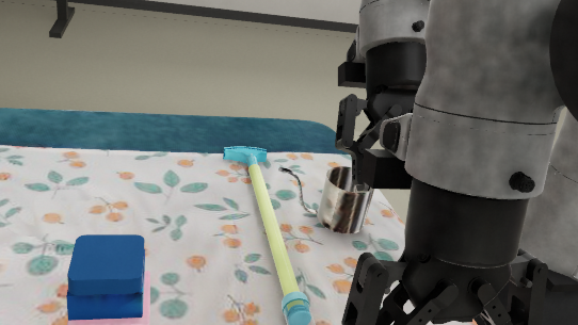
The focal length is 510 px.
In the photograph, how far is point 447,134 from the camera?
11.91 inches

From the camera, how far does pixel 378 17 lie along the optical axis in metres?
0.556

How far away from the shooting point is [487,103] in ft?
0.946

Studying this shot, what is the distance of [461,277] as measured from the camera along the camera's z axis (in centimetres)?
34.8

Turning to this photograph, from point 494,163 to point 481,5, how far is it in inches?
3.51

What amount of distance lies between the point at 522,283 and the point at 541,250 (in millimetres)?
426

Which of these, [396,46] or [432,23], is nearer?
[432,23]

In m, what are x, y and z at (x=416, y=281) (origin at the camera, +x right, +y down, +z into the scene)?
(0.085, 0.079, 0.340)

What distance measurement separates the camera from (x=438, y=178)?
310 millimetres

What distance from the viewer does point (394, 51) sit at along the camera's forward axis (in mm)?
550

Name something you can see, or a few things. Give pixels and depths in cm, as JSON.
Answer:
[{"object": "dark blue block", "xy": [97, 294], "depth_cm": 45.0}, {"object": "silver metal mug", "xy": [352, 213], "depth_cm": 73.3}]

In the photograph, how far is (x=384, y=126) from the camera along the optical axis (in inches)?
15.71

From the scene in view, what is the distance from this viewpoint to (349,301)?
355 millimetres

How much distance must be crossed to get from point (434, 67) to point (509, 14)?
0.176ft

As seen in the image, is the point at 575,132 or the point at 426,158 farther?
the point at 575,132

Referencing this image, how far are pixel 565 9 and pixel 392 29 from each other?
348 millimetres

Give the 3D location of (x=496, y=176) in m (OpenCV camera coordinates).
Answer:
(0.120, 0.008, 0.296)

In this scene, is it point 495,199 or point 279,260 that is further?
point 279,260
